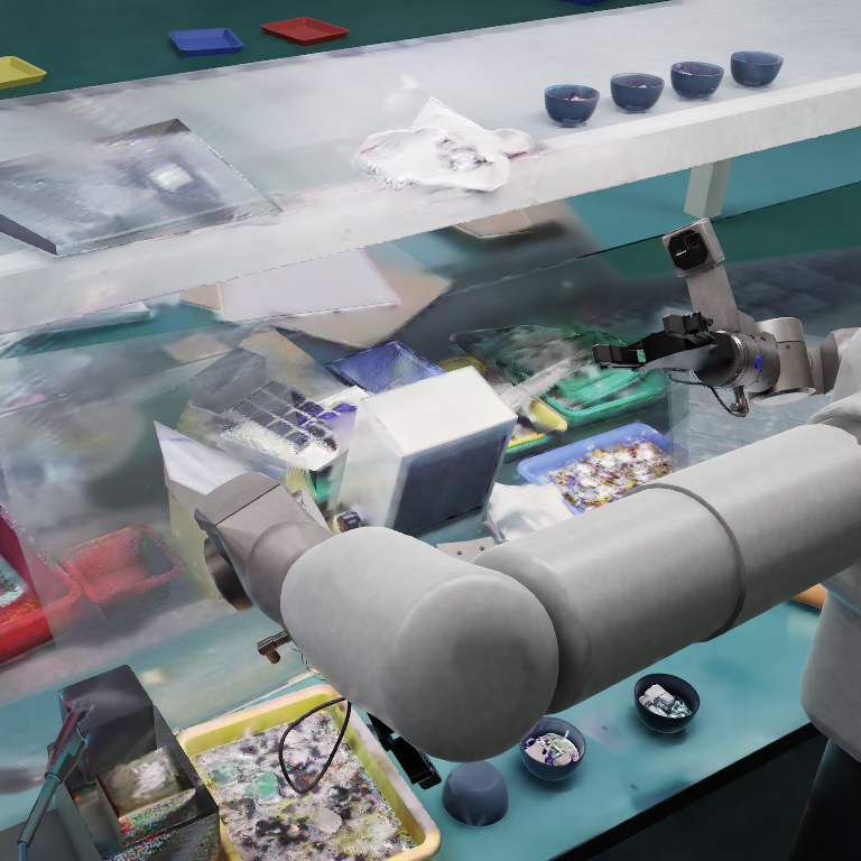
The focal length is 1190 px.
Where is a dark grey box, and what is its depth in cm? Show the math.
Location: (147, 806)
Endpoints: (72, 685), (146, 837)
Apparent size = √((146 − 72)² + (837 − 685)²) = 169 px
Actual size ≈ 14.3 cm
Depth = focal length × actual size ÷ apparent size = 1190 × 14.3 ÷ 169 = 100.7 cm
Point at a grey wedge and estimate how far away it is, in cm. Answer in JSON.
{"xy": [46, 203], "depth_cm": 109.0}
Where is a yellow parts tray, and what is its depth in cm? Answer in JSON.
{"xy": [420, 829], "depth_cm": 103.7}
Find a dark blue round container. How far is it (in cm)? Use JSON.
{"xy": [548, 740], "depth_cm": 113.1}
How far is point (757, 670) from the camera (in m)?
1.234
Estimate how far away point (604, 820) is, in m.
1.074
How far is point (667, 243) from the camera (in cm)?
122.4
